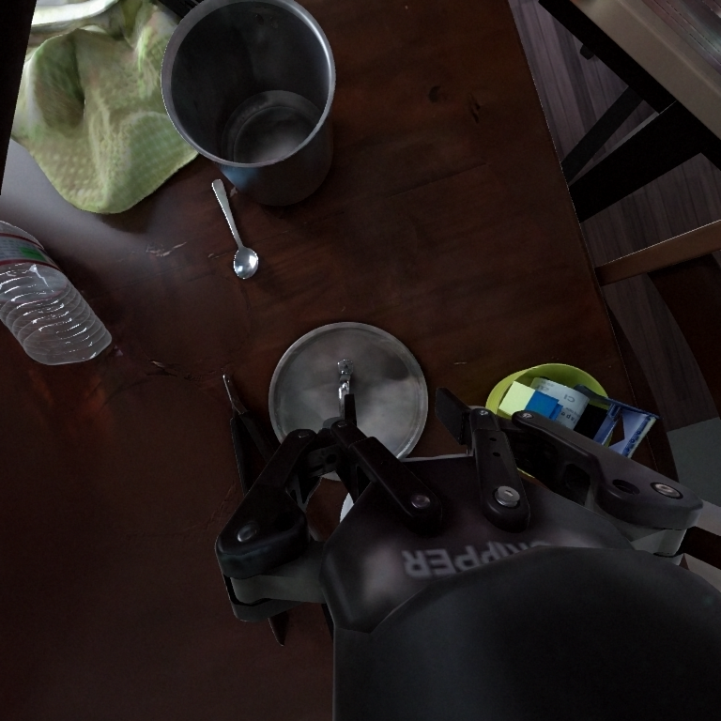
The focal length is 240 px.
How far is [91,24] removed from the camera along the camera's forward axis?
0.270 meters

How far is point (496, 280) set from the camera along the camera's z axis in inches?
11.40

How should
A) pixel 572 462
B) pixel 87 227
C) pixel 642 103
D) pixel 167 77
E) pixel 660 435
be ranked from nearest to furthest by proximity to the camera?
pixel 572 462 < pixel 167 77 < pixel 87 227 < pixel 660 435 < pixel 642 103

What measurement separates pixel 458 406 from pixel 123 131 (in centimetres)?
44.9

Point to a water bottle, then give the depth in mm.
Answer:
(52, 298), 250 mm

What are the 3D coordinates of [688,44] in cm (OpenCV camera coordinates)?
(36.9, -35.5, 26.8)

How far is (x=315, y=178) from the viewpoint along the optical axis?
0.866ft

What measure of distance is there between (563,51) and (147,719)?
2203 mm

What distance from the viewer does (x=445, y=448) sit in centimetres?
29.4

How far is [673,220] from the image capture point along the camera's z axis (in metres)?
1.012

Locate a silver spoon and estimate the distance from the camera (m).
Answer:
(248,266), 0.289 m

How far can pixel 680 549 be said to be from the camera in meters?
0.073

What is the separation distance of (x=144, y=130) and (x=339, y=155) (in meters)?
0.224

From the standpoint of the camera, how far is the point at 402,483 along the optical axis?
0.075 meters

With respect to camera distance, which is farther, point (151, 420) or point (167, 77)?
point (151, 420)

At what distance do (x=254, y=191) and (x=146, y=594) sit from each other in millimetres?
507

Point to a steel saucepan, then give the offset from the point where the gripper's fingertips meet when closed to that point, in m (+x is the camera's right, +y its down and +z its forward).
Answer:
[268, 125], offset (-0.135, -0.310, 0.115)

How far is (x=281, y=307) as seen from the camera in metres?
0.294

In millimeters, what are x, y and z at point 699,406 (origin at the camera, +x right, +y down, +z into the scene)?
(1464, 200, 1030)

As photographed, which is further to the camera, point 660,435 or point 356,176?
point 660,435
